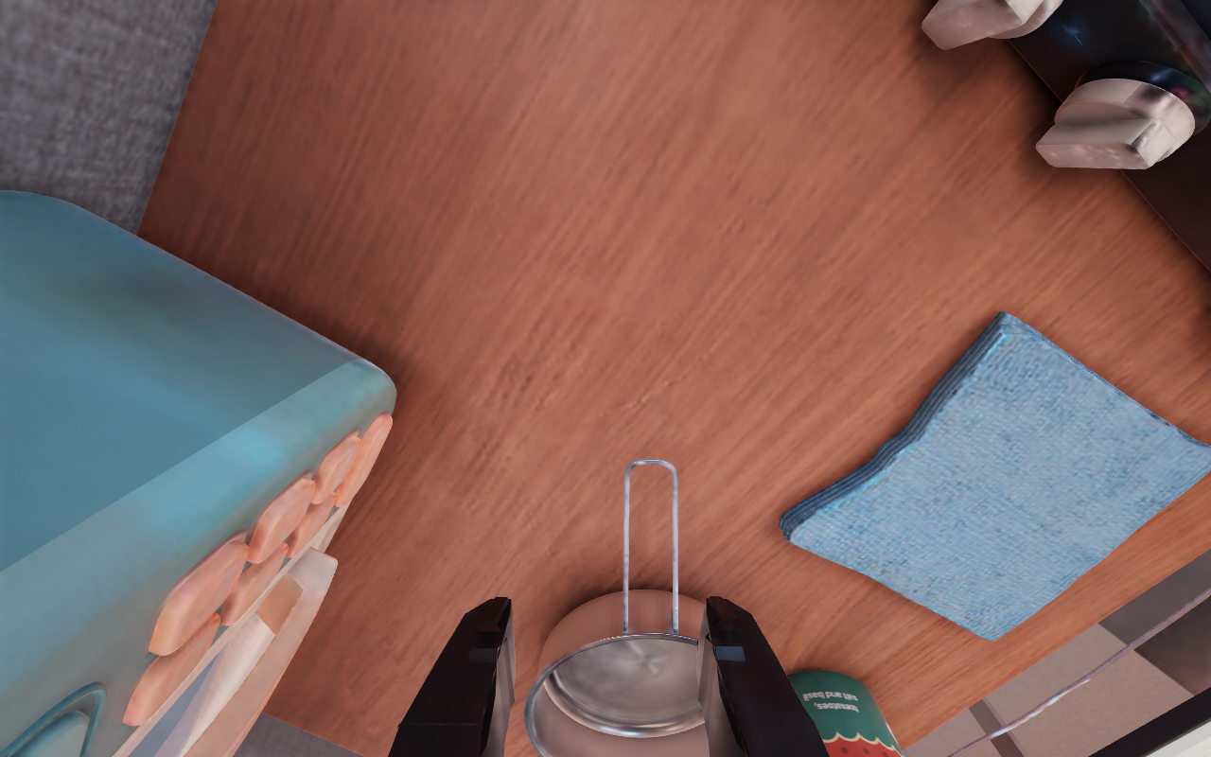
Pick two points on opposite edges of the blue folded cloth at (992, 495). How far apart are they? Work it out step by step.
Actual span ≈ 10.4 cm
Edges: (892, 590), (1111, 385)
Apparent span = √((1111 - 892)² + (590 - 385)²) = 300 px
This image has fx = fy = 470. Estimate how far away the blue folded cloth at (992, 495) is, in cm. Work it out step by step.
Distance = focal length × actual span / apparent span = 470 × 10.4 / 300 = 16.3 cm
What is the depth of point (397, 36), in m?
0.133
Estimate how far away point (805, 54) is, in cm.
13.3
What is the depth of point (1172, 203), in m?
0.136
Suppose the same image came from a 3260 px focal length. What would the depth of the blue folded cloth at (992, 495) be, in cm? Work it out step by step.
Distance = focal length × actual span / apparent span = 3260 × 10.4 / 300 = 113.0 cm
